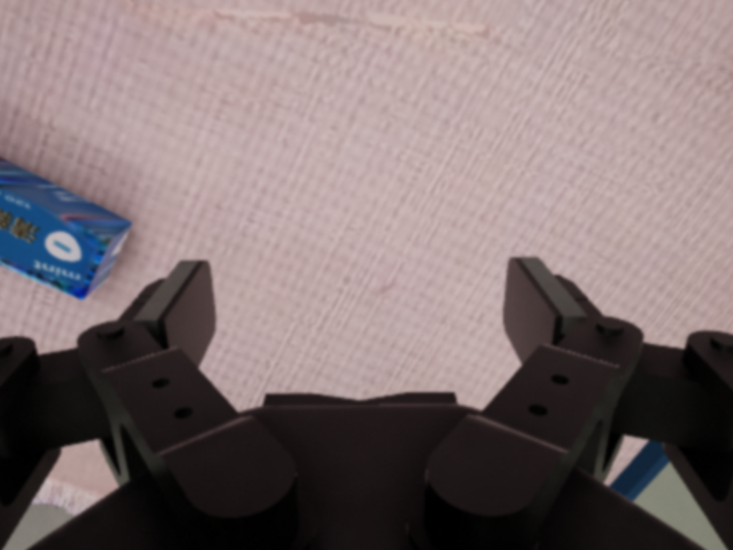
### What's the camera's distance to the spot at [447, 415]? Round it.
9 cm

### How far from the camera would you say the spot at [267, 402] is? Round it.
9 cm

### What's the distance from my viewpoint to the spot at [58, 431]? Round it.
10 cm

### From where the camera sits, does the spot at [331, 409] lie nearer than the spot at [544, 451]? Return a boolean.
False

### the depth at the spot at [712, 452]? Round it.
11 cm

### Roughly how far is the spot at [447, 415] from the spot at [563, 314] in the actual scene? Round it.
4 cm

